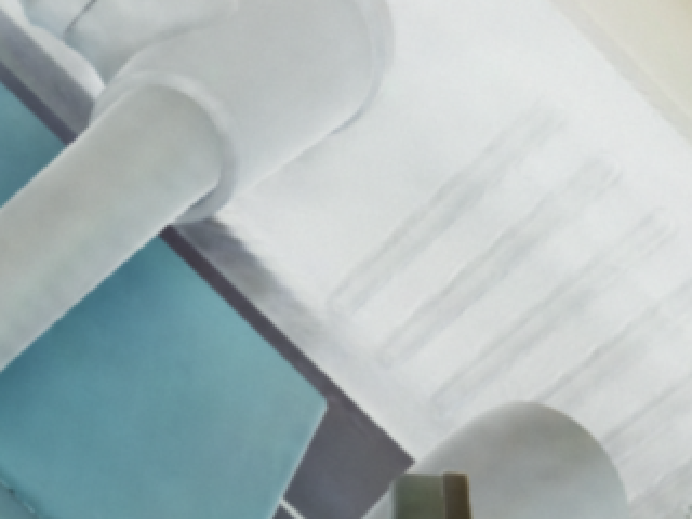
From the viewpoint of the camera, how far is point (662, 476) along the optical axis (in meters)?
0.45

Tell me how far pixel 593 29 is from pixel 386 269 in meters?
0.08

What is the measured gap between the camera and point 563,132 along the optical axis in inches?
16.29

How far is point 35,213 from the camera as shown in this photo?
0.31 m

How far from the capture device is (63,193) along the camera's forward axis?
1.038 feet

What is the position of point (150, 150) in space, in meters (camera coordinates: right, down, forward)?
(-0.037, -0.021, 0.338)

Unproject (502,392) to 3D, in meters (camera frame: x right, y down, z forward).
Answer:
(0.040, 0.034, 0.450)

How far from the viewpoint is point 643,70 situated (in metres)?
0.42

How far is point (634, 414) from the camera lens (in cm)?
44.0

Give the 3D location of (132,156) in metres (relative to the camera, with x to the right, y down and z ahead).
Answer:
(-0.040, -0.019, 0.333)

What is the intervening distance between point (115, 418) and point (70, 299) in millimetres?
50

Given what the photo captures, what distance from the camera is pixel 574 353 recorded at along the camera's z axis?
438mm

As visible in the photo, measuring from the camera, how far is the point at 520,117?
0.42 meters

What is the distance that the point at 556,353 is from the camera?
1.444 feet
